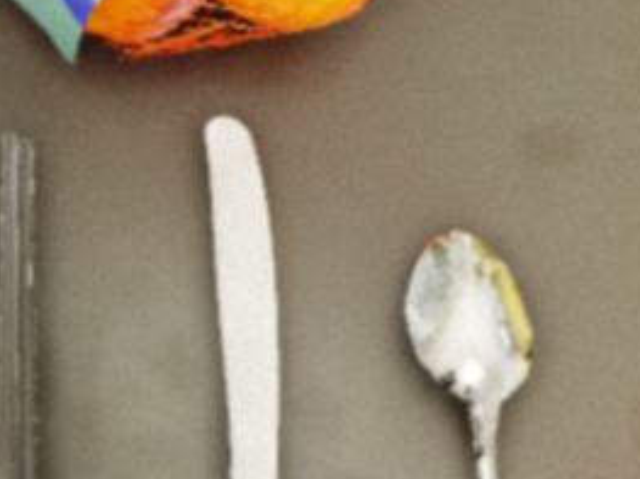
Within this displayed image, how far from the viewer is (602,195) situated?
336mm

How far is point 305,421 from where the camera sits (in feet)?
0.963

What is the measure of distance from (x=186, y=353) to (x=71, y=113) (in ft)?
0.258

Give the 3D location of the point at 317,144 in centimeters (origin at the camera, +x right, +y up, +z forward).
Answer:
(-0.2, 2.8, 31.7)

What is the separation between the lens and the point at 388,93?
328 millimetres

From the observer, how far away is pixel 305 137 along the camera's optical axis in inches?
12.48

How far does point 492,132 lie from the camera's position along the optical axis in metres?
0.333

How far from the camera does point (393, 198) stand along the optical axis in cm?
31.9

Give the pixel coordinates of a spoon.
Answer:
[453,312]

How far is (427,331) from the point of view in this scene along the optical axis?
302 millimetres

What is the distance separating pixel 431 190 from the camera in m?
0.322

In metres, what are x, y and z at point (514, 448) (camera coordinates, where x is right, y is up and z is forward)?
(0.053, -0.059, 0.307)
